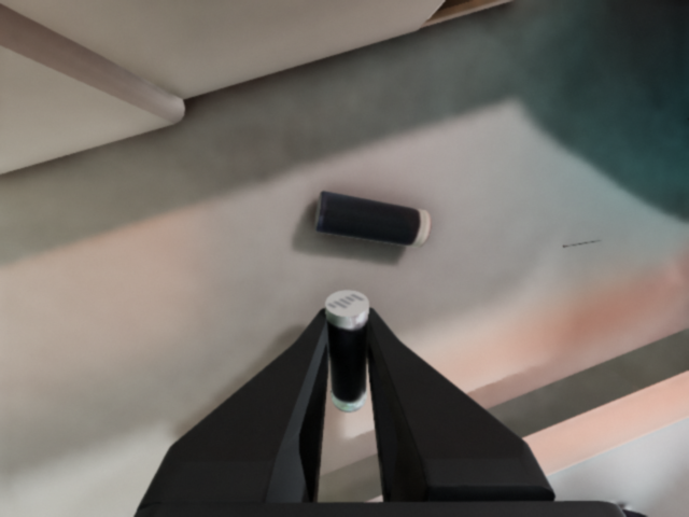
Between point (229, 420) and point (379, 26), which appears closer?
point (229, 420)

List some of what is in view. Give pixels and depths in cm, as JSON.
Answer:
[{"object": "black thread spool", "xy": [349, 380], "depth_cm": 11.4}]

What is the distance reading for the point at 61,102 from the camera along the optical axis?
0.221ft

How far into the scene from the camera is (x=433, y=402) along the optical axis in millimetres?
53

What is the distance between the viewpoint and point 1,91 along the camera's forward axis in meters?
0.056

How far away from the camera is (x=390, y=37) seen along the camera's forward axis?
0.108 m

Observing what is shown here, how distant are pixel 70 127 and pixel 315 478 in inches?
5.29

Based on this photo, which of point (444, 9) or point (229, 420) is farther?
point (444, 9)

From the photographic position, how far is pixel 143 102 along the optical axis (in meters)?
0.082

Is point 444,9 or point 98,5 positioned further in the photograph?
point 444,9

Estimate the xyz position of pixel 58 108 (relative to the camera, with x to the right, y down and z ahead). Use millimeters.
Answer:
(-76, -40, 69)

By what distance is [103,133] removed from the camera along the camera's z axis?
0.094 meters

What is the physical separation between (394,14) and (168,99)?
3.32 inches

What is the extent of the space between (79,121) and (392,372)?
0.118m

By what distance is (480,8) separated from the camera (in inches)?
4.24

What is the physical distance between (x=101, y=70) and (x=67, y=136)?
4.2 centimetres

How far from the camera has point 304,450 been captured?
3.34 inches

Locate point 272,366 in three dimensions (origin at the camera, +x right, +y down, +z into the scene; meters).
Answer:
(-0.019, 0.028, 0.068)
